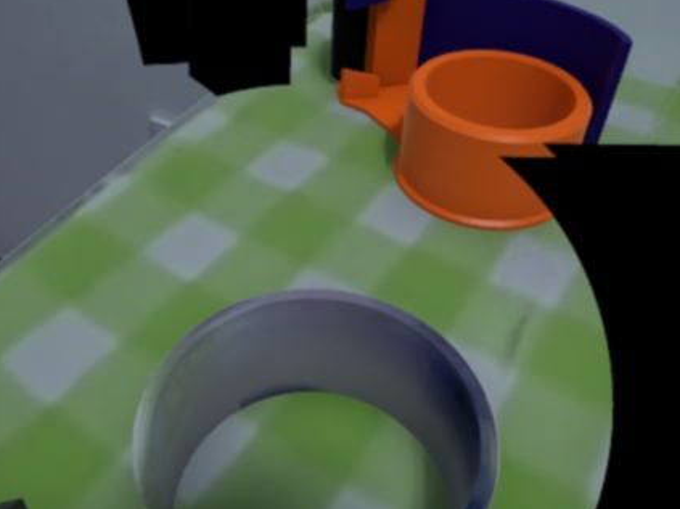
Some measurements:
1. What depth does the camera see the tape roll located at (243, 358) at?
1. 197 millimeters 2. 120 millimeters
1
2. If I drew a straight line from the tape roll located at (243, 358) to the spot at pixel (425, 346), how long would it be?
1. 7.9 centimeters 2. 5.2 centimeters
2
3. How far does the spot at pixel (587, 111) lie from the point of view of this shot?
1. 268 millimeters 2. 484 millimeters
1
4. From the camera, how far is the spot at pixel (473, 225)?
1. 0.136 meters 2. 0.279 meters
2
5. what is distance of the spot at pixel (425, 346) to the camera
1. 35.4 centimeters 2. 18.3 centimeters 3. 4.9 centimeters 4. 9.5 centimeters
2
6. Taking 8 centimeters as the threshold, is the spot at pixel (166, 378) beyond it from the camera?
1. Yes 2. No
1
